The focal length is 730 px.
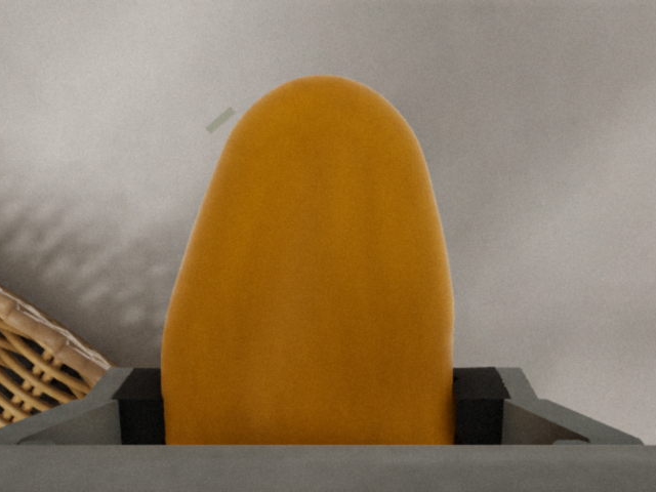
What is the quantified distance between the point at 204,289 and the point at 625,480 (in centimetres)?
6.8

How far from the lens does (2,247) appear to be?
0.234 meters

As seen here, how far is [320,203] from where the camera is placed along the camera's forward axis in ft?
0.379

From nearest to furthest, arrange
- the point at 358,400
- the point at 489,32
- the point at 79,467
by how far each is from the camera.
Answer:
1. the point at 79,467
2. the point at 358,400
3. the point at 489,32

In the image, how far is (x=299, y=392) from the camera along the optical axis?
0.114m

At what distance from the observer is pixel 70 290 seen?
23.7 centimetres

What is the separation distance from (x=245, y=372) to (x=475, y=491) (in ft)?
0.148

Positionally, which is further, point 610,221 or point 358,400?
point 610,221

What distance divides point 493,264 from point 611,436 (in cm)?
12.3

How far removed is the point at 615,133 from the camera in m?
0.220

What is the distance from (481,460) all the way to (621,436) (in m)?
0.034

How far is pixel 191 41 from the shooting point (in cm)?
21.8

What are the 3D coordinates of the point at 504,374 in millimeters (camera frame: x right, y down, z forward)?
(33, 24, 137)

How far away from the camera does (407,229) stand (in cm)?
12.1

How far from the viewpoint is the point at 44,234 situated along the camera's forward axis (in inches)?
9.17

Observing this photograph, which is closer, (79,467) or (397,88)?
(79,467)

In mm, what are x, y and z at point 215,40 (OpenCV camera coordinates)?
(-33, -61, 217)
